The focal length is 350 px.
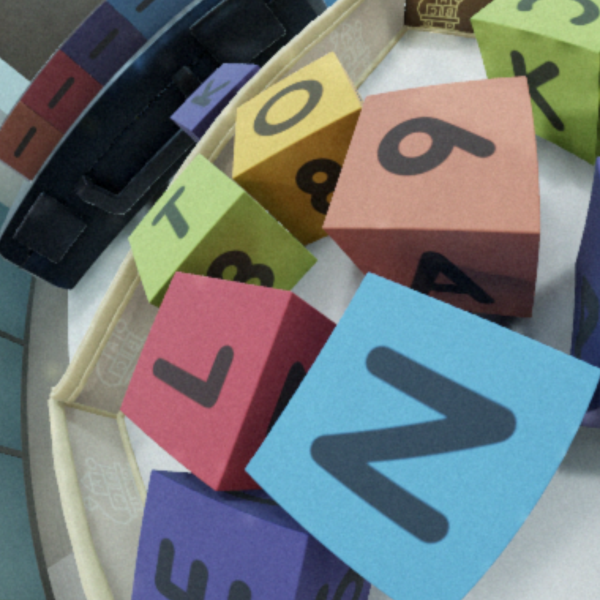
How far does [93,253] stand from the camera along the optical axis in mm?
272

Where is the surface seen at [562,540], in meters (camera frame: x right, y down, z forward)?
(0.070, 0.066, 0.061)

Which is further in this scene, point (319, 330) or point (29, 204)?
point (29, 204)

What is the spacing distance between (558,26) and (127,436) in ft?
0.823

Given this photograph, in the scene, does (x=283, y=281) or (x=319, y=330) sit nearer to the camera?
(x=319, y=330)

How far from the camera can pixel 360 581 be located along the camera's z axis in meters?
0.076

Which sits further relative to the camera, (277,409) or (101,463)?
(101,463)

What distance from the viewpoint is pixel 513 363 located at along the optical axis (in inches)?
1.96

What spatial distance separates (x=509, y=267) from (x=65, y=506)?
172mm

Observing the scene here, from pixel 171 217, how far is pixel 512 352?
0.395 ft

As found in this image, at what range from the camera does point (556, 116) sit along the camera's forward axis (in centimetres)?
9.0

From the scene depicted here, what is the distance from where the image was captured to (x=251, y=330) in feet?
0.270

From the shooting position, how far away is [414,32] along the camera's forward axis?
172 mm

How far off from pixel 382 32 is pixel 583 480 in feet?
0.785

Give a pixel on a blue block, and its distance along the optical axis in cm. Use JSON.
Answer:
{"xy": [390, 468], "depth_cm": 5.4}

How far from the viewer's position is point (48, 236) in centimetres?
23.3

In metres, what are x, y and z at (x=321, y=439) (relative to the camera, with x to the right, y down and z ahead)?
(0.004, 0.026, 0.063)

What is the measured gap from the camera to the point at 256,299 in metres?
0.086
